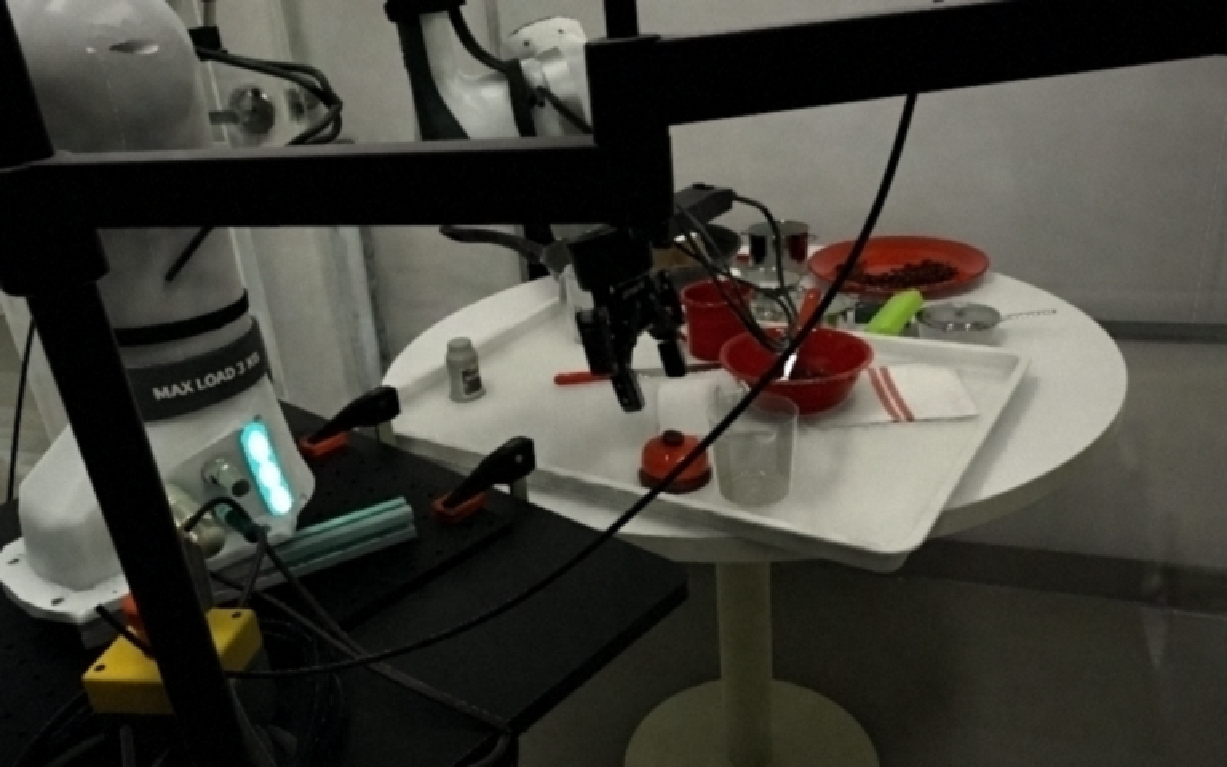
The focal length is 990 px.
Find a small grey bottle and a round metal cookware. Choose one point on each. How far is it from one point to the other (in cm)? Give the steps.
Small grey bottle: pixel (457, 361), depth ≈ 115.1 cm
Round metal cookware: pixel (986, 317), depth ≈ 120.3 cm
Gap in the image plane ≈ 63.9 cm
Depth gap = 120.3 − 115.1 = 5.2 cm
Straight-line distance = √(gap in the image plane² + depth gap²) = √(63.9² + 5.2²) = 64.1 cm
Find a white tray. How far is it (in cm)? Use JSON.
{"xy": [881, 481], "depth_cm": 92.1}
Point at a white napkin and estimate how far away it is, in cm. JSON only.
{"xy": [932, 401], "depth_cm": 105.7}
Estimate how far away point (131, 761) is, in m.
0.479
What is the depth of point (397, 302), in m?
2.113
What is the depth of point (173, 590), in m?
0.467
